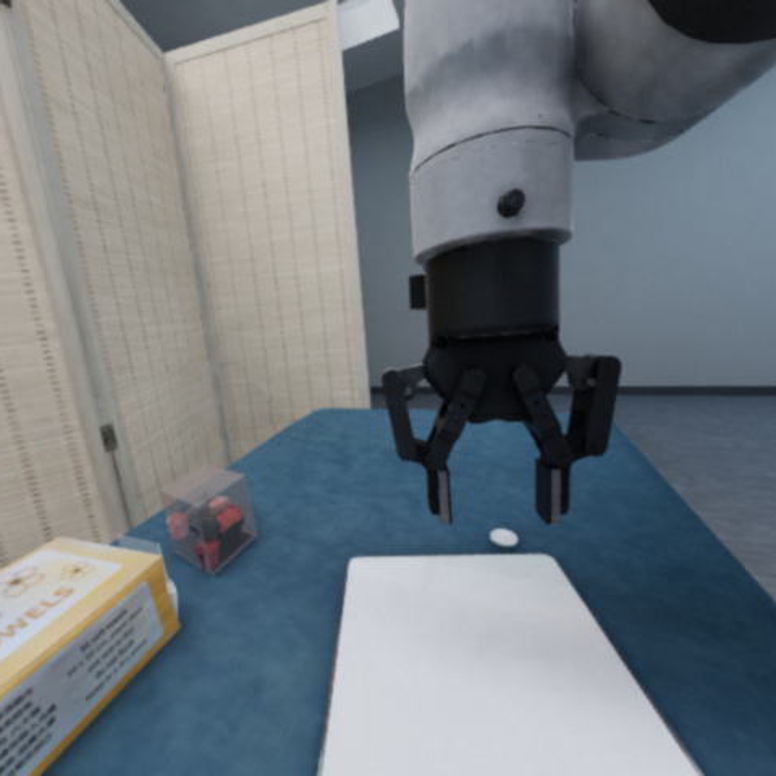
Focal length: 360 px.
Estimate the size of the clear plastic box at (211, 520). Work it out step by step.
True size ≈ 12.6 cm
Edges: (198, 467), (223, 565)
Apparent size = sqrt((223 - 198)^2 + (565 - 467)^2) = 101 px
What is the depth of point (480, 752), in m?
0.22
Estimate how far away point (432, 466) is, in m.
0.23
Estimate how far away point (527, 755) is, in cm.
22.0
